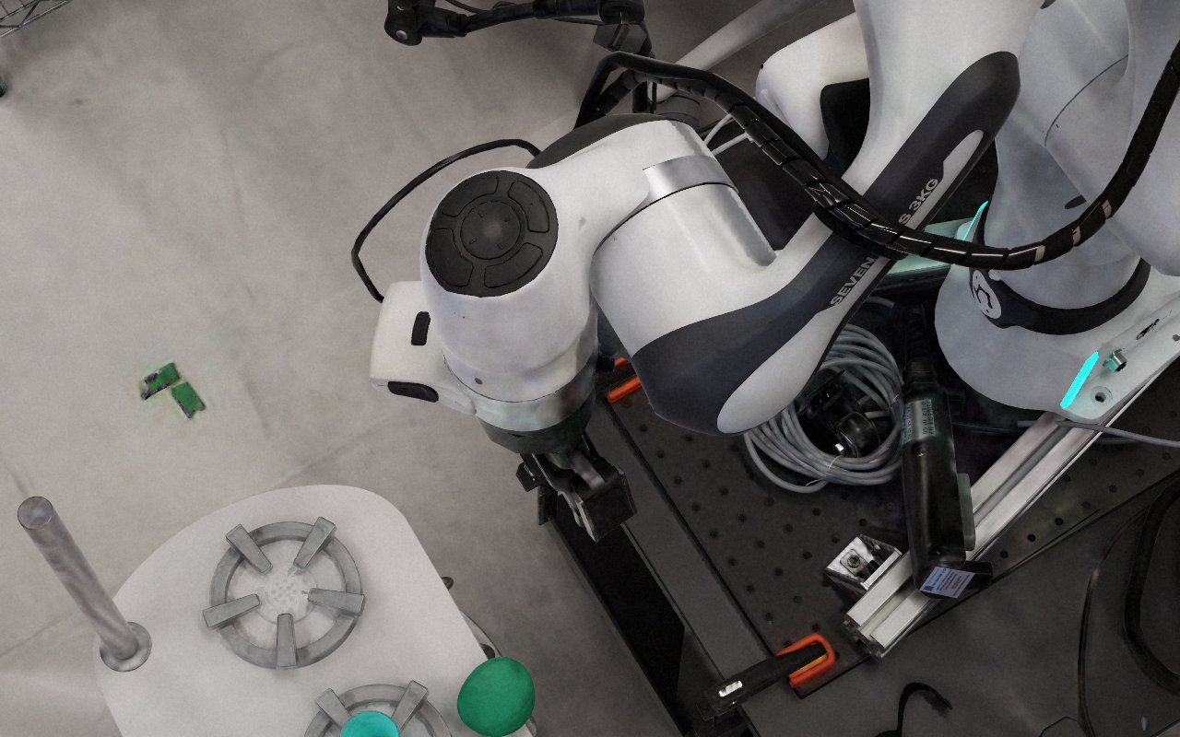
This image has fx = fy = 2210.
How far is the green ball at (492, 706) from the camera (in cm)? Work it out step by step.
True span ~ 6.8 cm
Opposite edges: (479, 734), (516, 660)
Apparent span = sqrt((516 - 479)**2 + (734 - 660)**2) = 83 px
Depth = focal length * true span / apparent span = 2210 * 6.8 / 83 = 181.1 cm
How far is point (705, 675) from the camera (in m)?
2.100
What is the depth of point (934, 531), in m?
1.577
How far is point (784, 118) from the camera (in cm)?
166.3
